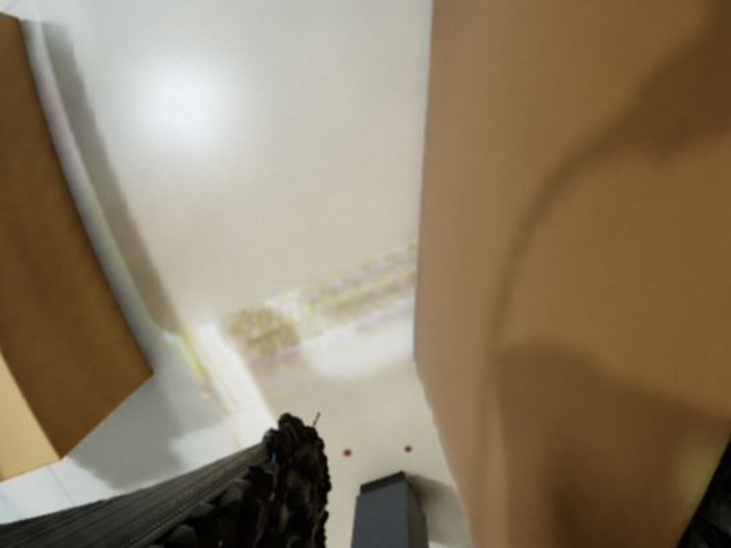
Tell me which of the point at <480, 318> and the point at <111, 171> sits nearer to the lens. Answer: That's the point at <480, 318>.
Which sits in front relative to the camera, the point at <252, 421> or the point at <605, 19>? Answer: The point at <605, 19>, by the look of it.
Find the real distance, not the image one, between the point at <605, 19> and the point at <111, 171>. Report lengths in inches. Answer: Somewhere around 14.0 inches.
